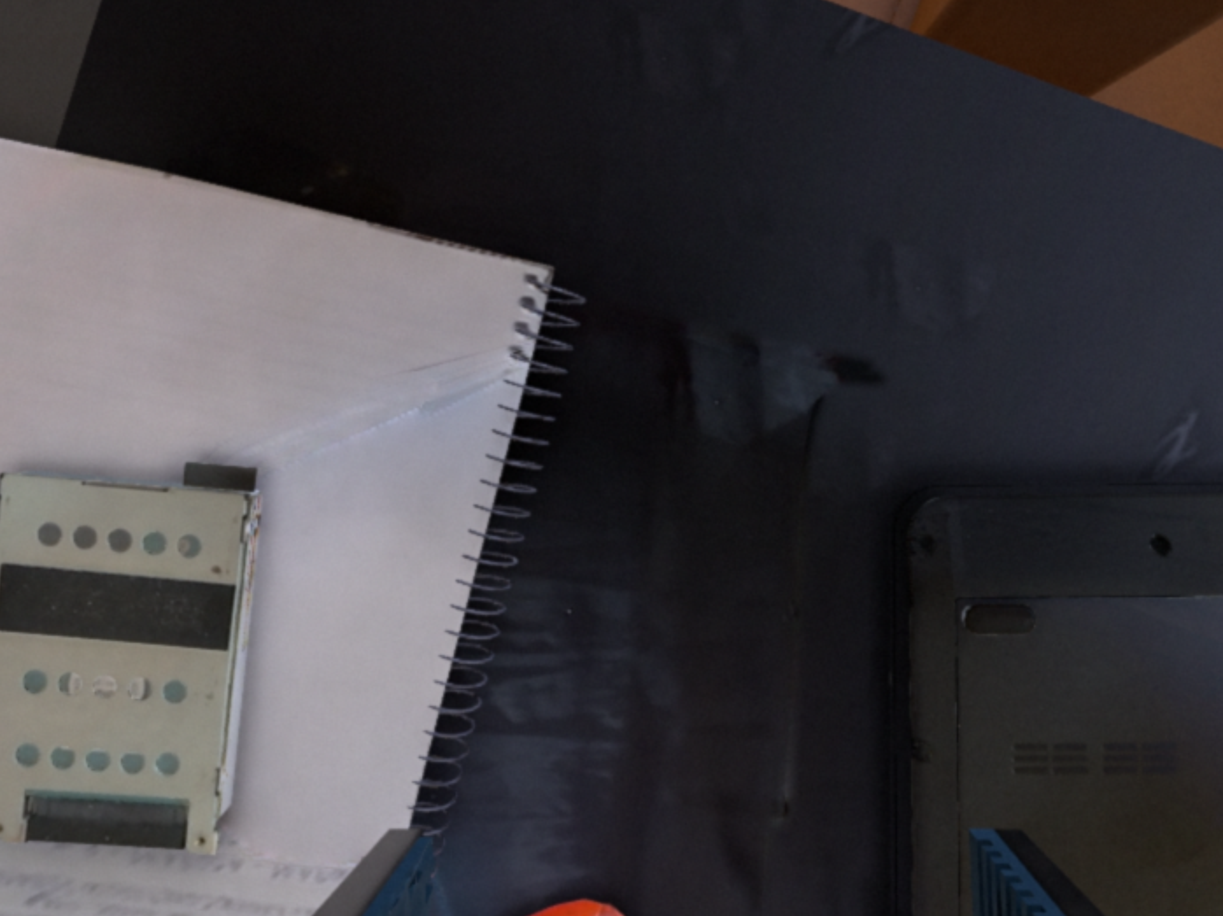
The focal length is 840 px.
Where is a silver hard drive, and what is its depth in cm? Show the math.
Pixel: (111, 685)
Opposite edges: (96, 844), (131, 478)
Size in pixels = sqrt((131 - 96)^2 + (844 - 478)^2) = 368 px
Physical size ≈ 11.3 cm
Depth = focal length * physical size / size in pixels = 840 * 11.3 / 368 = 25.8 cm
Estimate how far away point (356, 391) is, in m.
0.270
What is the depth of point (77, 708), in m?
0.255
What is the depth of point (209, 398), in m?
0.267
